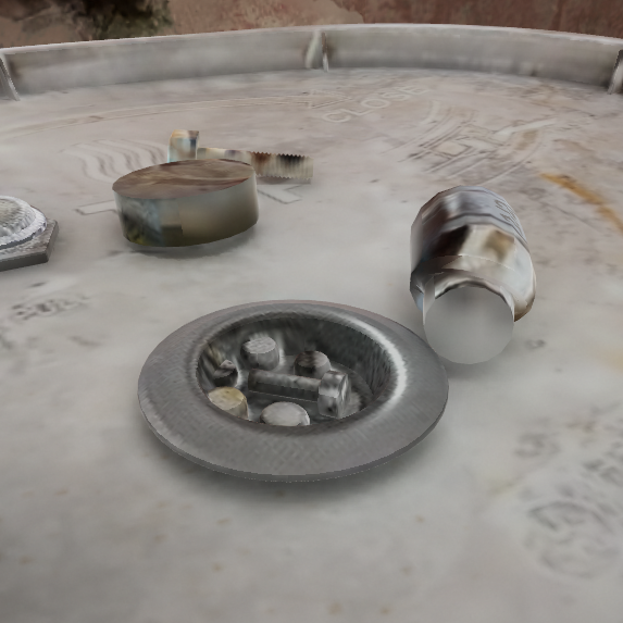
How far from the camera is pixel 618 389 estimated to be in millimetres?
174

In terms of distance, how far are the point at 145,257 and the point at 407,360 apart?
101 millimetres

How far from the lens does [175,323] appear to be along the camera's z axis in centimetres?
20.2

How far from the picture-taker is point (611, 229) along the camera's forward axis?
24.1 centimetres

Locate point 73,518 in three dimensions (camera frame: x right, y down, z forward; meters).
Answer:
(-0.043, 0.037, 0.141)

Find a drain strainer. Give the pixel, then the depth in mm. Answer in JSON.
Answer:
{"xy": [228, 376], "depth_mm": 171}

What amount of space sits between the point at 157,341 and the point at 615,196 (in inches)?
6.44

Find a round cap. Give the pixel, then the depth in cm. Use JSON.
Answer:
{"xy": [207, 213], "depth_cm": 22.8}

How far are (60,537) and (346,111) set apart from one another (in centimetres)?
26.5

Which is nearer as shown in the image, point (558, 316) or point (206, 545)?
point (206, 545)

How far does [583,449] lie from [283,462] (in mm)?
63

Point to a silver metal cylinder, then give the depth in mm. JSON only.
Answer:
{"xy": [469, 301], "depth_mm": 168}

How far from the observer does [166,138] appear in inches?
13.15

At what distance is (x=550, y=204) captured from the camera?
0.26 metres

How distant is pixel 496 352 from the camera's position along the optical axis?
0.568ft

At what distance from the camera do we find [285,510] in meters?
0.14

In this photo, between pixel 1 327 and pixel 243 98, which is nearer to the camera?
pixel 1 327

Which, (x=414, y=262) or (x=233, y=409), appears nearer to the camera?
(x=233, y=409)

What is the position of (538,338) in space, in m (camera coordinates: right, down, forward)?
(0.057, 0.007, 0.193)

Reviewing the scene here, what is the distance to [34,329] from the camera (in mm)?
197
